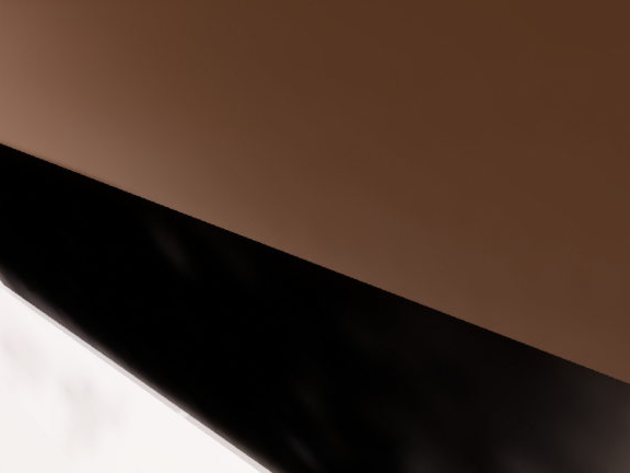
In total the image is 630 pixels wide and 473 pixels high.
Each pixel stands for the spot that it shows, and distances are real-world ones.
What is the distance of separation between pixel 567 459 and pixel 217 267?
21.63 inches

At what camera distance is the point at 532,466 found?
2.230 ft

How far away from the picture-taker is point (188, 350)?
128.0 centimetres

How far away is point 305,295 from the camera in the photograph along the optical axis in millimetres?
783

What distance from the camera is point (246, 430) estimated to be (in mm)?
1368

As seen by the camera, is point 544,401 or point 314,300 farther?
point 314,300

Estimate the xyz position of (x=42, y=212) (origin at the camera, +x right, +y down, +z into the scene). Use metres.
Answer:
(-0.632, -0.054, 1.365)

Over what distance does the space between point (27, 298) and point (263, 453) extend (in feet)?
4.119

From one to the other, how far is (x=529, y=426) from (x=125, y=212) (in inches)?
28.86

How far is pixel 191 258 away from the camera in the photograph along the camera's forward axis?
37.76 inches

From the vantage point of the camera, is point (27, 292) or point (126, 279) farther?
point (27, 292)

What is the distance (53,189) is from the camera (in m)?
1.209

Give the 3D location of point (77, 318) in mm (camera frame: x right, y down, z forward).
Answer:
(-739, 253, 1827)

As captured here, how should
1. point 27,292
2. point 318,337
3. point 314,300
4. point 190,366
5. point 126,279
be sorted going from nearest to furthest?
point 314,300 < point 318,337 < point 126,279 < point 190,366 < point 27,292

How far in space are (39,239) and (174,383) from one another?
0.512 metres

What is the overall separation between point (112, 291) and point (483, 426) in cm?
97.7

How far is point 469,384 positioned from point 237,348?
1.715ft

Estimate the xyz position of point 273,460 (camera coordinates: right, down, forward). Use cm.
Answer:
(-9.6, 52.4, 137.0)

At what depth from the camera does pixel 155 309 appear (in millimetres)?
1251

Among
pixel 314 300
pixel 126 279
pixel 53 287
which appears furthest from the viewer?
pixel 53 287

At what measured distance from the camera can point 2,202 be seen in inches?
60.71

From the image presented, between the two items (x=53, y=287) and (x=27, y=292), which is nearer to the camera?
(x=53, y=287)

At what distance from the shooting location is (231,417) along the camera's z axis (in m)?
1.384
